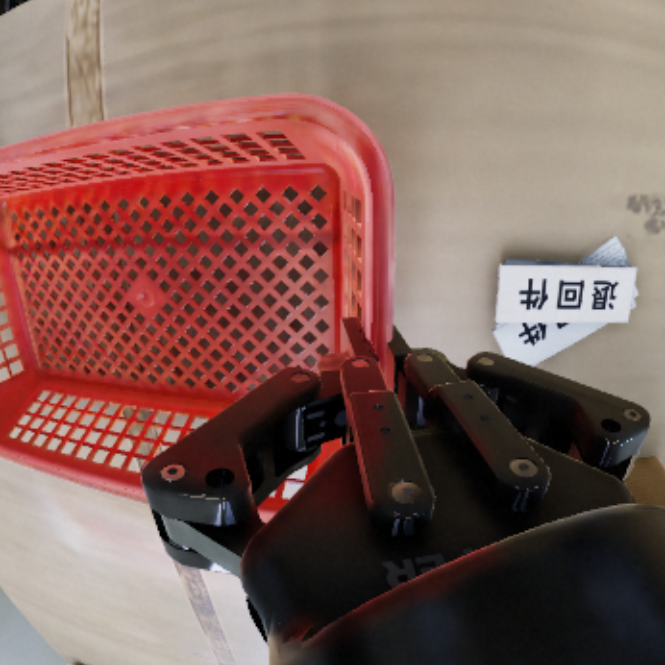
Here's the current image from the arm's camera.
The surface at <533, 264> from the white return label located at <564, 296>, distance?
[1] 24 mm
[2] 11 mm
[3] 5 mm
[1]

How far is the white return label located at <564, 296> from me, looking through this camera?
[1] 116 mm
[2] 351 mm
[3] 201 mm
[3]

Looking from the camera, how much further away is the surface at <10, 492> than the surface at <337, 337>?
[1] 255 mm
[2] 132 mm
[2]

Could you work out the distance between the surface at <122, 252> and the surface at <496, 156>?
[1] 208 mm
[2] 120 mm
[3] 360 mm
[4] 623 mm
[1]

Give the depth of the surface at <496, 156> relative to the camera.
[1] 312 mm
[2] 188 mm
[2]

Tell me the distance between the camera and the surface at <533, 264>.
[1] 84 mm
[2] 200 mm
[3] 130 mm
[2]

depth from camera for the surface at <323, 214>
[1] 121 mm
[2] 72 mm
[3] 203 mm
[3]

